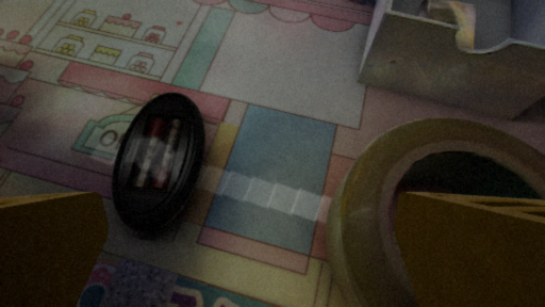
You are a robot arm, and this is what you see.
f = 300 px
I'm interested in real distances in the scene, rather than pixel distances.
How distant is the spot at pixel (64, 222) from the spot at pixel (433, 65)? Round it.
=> 20 centimetres
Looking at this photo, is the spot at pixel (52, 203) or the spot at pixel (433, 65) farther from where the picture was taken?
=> the spot at pixel (433, 65)
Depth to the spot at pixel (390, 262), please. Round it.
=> 12 centimetres
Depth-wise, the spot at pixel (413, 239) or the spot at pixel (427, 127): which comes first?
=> the spot at pixel (413, 239)
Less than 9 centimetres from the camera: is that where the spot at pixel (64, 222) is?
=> yes
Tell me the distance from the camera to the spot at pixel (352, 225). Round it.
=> 13 centimetres
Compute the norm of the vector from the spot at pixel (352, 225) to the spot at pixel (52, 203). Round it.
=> 11 centimetres
